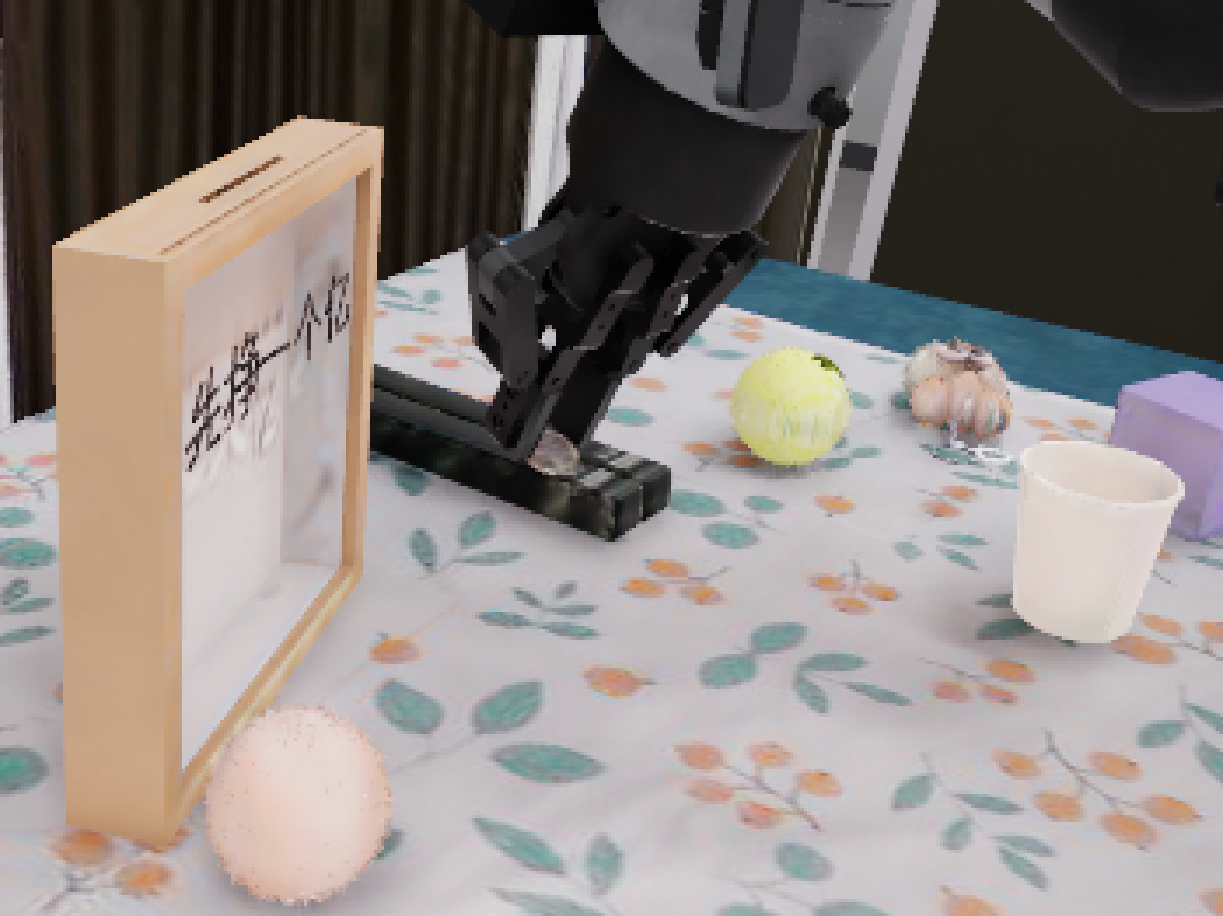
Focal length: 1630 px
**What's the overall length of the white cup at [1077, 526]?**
101 mm

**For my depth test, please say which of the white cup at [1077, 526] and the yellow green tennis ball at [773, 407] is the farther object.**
The yellow green tennis ball

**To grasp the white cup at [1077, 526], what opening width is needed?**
65 mm

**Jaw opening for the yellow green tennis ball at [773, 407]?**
68 mm

